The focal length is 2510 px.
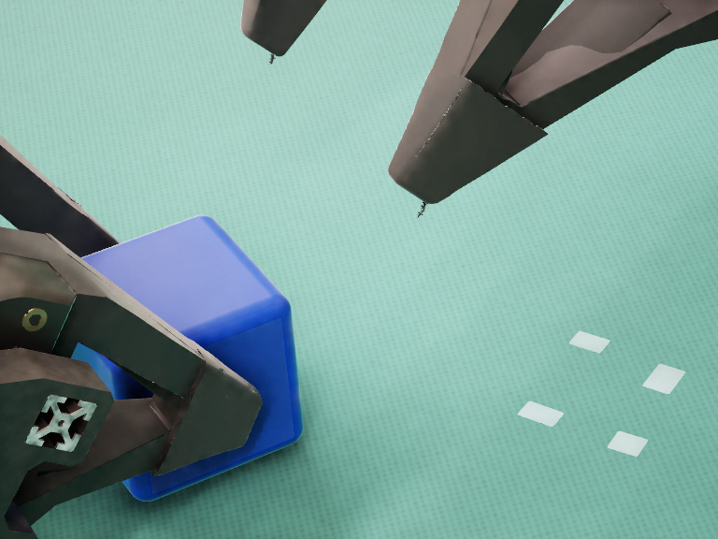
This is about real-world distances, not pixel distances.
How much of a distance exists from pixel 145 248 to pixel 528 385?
0.298 feet

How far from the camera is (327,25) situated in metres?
0.68

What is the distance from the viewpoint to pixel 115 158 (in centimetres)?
63.5

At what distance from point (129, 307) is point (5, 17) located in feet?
0.82

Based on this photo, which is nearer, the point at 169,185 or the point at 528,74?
the point at 528,74

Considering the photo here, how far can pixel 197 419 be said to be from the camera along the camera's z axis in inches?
19.56

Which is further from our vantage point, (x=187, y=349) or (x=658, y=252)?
(x=658, y=252)

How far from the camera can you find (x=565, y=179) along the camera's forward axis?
2.032 ft

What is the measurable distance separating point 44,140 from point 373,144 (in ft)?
0.28

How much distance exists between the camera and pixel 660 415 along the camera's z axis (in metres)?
0.54

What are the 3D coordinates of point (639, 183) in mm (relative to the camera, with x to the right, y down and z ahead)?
(69, -21, 617)

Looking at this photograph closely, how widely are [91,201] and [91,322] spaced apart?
6.87 inches

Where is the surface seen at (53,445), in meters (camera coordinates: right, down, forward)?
(-0.052, 0.030, 0.432)

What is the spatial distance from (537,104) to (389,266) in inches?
4.40

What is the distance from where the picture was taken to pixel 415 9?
0.69 meters

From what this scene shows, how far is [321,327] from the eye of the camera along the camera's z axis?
0.57 m

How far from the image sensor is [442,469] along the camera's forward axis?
532 millimetres

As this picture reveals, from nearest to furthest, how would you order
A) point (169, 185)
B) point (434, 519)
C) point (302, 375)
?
point (434, 519) < point (302, 375) < point (169, 185)

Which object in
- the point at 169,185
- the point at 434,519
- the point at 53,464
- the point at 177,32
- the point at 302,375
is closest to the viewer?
the point at 53,464

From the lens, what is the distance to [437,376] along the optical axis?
55.8 centimetres

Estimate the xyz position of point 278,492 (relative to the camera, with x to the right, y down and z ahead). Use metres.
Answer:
(-0.017, 0.047, 0.528)

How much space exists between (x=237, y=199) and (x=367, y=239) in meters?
0.04

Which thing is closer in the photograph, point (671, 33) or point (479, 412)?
point (671, 33)
